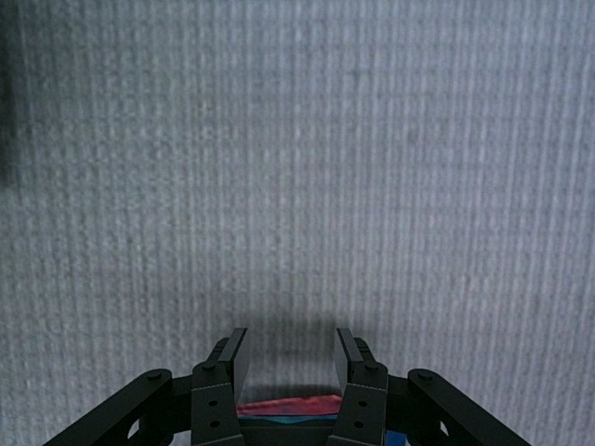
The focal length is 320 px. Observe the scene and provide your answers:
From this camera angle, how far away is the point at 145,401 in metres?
0.101

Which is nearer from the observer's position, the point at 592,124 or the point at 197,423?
the point at 197,423

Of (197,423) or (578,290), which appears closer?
(197,423)

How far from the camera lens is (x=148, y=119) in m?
0.163

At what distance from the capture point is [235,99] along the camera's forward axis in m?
0.161

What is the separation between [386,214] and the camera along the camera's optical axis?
0.169 metres

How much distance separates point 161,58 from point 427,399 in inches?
7.38

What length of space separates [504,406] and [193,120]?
0.784 ft

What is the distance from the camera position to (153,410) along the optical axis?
10.9 centimetres

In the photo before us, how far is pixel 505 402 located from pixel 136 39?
0.928 feet

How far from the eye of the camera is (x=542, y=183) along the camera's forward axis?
0.548 ft

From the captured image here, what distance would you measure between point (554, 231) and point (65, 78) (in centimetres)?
26.8

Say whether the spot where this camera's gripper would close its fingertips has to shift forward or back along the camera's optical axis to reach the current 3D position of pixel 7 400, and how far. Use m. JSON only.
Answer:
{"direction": "forward", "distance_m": 0.024}

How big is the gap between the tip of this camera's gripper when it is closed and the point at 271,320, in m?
0.023

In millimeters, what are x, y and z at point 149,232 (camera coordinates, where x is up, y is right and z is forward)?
(-5, -80, 171)

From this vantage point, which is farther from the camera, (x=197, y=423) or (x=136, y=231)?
(x=136, y=231)

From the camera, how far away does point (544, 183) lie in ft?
0.547

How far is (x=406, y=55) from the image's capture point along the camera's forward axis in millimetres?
158

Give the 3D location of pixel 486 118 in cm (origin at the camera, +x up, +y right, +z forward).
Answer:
(5.4, 9.7, 16.2)

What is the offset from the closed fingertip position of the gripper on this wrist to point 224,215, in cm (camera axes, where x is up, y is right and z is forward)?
(6.8, -3.7, 0.9)

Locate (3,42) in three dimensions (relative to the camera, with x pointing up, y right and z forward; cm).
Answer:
(9.0, -14.7, 15.7)

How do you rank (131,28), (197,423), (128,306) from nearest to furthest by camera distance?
(197,423), (131,28), (128,306)

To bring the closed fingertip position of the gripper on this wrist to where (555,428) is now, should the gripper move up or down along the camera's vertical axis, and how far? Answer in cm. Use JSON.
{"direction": "down", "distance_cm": 5.7}

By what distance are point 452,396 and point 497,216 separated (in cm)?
10.6

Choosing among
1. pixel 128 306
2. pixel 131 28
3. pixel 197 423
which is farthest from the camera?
pixel 128 306

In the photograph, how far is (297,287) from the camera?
0.175 metres
